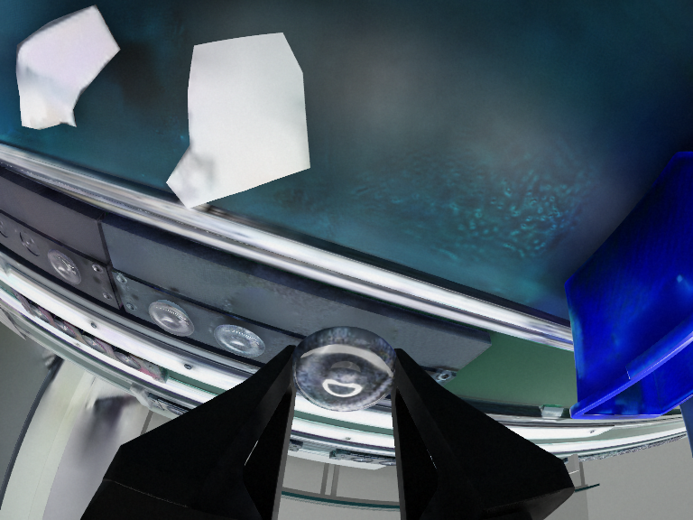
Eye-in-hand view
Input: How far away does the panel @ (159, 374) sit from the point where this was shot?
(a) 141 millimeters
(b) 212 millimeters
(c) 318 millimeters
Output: c
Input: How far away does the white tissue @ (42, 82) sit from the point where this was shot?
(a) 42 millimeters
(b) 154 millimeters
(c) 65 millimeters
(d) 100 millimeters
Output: d
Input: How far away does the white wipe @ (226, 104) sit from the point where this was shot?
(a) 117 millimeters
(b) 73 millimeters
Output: a
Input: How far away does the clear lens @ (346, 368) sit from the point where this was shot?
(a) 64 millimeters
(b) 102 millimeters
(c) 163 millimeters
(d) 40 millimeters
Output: b
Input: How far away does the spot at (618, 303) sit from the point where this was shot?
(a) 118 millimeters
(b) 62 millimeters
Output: a
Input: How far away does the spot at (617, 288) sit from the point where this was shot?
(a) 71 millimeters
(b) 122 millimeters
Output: b
